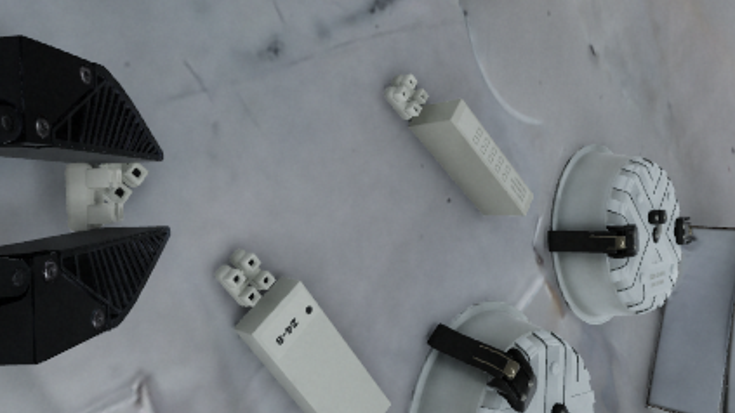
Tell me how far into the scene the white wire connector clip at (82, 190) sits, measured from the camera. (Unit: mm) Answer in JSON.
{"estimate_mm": 179}
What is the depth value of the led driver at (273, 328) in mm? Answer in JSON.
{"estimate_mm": 258}
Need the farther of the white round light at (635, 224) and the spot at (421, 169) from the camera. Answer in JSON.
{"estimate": "white round light at (635, 224)"}
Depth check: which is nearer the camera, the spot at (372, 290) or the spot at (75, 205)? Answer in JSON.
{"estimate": "spot at (75, 205)"}
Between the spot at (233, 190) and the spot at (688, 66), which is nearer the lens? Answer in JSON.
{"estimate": "spot at (233, 190)"}
